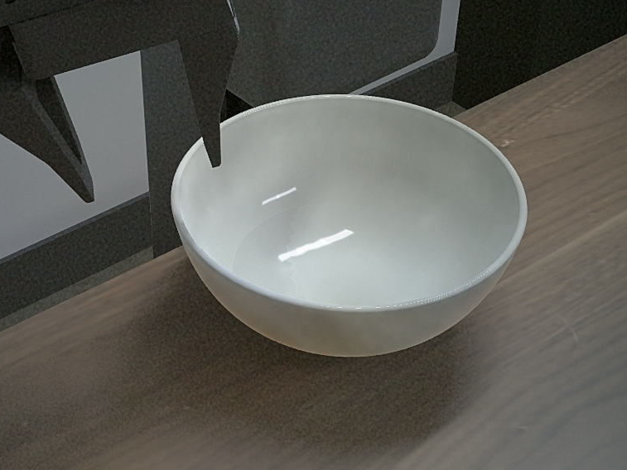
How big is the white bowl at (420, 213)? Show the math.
Actual size ≈ 14.0 cm
Edge pixels: (176, 225), (525, 225)
Apparent size = 525 − 176 = 349 px
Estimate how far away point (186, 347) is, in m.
0.52
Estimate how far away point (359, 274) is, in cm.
54.1
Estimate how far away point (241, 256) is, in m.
0.54
